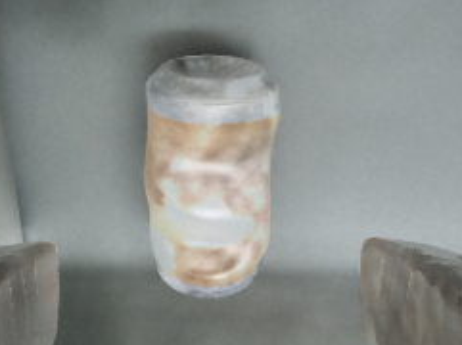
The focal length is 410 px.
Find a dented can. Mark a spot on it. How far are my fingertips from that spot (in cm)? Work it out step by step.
Where the fingertips would meet: at (207, 266), depth: about 9.4 cm
Dented can: at (204, 98), depth: about 16.2 cm
Forward = object depth - fingertip depth = 16.2 - 9.4 = 6.8 cm
Right of the fingertips: about 0.1 cm
Down from the fingertips: about -4.3 cm
Distance = sqrt(forward^2 + right^2 + down^2) = sqrt(6.8^2 + 0.1^2 + (-4.3)^2) = 8.0 cm
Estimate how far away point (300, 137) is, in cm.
23.3
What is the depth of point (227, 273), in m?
0.20
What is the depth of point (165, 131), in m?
0.17
